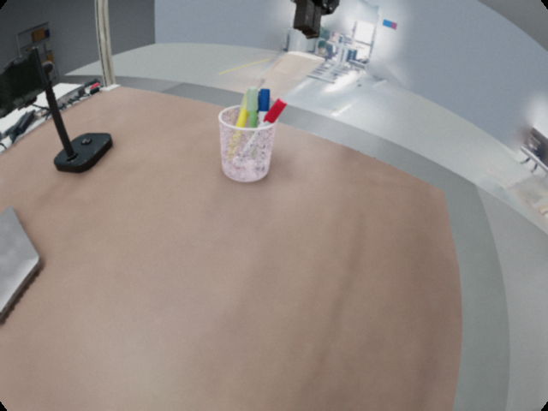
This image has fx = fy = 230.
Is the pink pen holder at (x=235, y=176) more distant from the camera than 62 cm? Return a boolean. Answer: False
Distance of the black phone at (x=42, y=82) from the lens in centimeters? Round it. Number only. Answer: 17
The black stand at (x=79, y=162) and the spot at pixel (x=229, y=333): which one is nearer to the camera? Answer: spot at pixel (x=229, y=333)
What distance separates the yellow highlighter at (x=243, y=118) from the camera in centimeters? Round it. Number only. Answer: 35
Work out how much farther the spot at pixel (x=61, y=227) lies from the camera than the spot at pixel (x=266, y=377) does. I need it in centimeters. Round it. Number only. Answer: 7
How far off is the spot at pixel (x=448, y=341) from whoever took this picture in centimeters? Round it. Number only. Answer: 21
